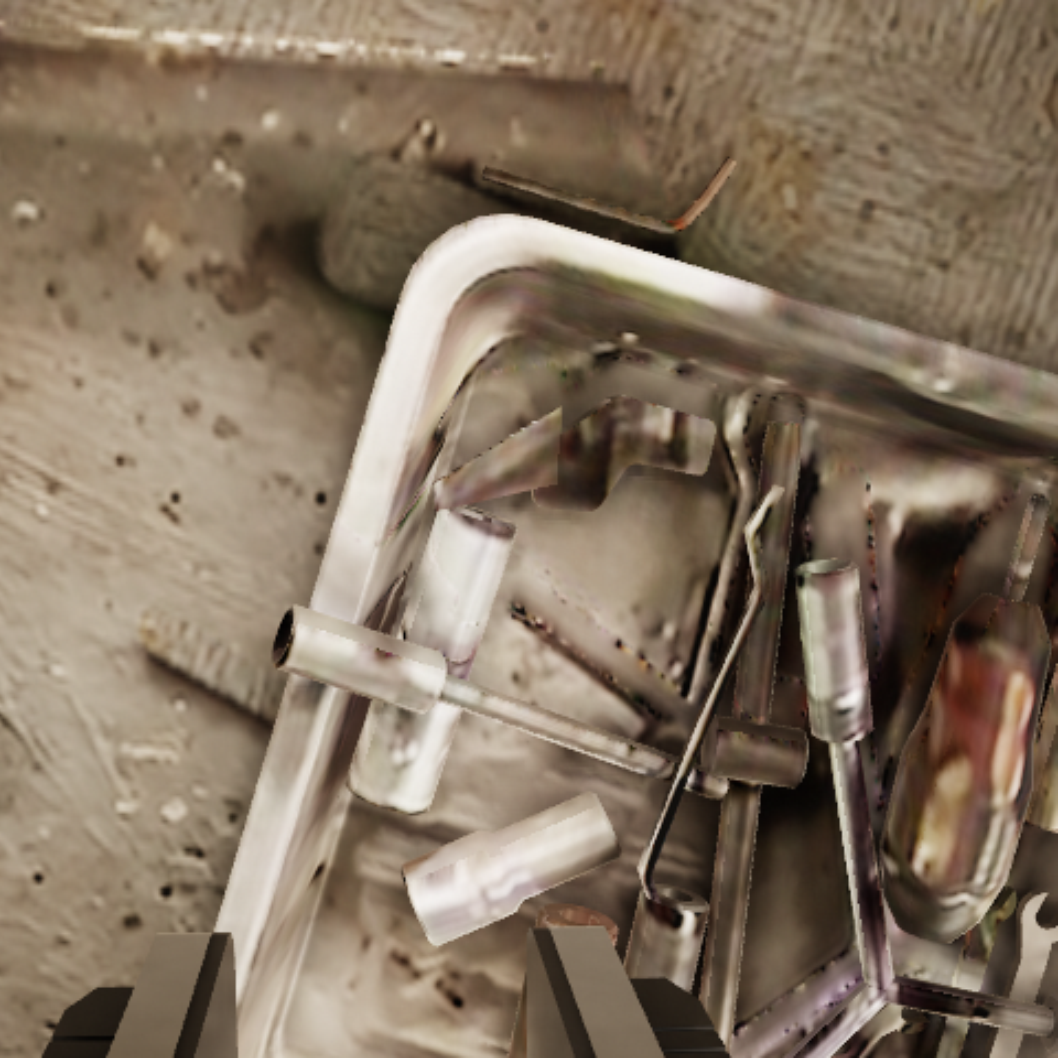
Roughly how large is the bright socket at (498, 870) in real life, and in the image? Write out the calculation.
True size ≈ 6.2 cm
Opposite edges: (414, 906), (610, 823)
Apparent size = sqrt((610 - 414)^2 + (906 - 823)^2) = 213 px
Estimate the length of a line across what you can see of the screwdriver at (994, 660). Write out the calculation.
True size ≈ 13.3 cm
Opposite edges: (925, 938), (1035, 496)
Apparent size = sqrt((1035 - 925)^2 + (938 - 496)^2) = 455 px
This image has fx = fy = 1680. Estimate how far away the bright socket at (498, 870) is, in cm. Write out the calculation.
Distance from the camera = focal length * true size / apparent size = 1680 * 6.2 / 213 = 48.9 cm
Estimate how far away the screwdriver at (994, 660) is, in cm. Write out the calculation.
Distance from the camera = focal length * true size / apparent size = 1680 * 13.3 / 455 = 49.1 cm
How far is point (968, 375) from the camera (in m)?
0.474
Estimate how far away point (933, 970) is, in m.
0.523
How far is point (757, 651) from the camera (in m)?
0.499
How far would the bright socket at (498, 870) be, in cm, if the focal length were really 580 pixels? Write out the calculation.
Distance from the camera = focal length * true size / apparent size = 580 * 6.2 / 213 = 16.9 cm
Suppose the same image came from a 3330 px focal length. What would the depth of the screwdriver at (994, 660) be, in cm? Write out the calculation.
Distance from the camera = focal length * true size / apparent size = 3330 * 13.3 / 455 = 97.3 cm
